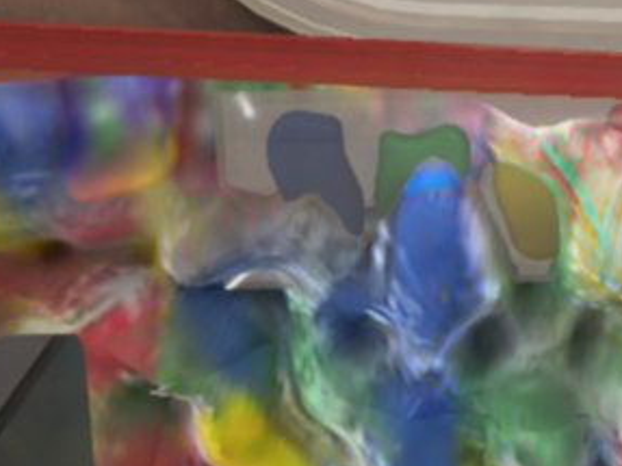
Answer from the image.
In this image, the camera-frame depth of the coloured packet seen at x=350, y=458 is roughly 23.3 cm.
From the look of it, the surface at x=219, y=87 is 22.4 cm from the camera.
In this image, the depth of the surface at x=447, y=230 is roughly 20.9 cm.
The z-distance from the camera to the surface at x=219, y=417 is 22.0 cm.
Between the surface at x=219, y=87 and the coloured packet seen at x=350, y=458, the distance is 6.0 cm.
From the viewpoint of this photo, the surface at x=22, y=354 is 14.4 cm away.
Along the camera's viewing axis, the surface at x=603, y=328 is 23.0 cm out.
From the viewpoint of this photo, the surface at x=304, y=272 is 21.9 cm away.
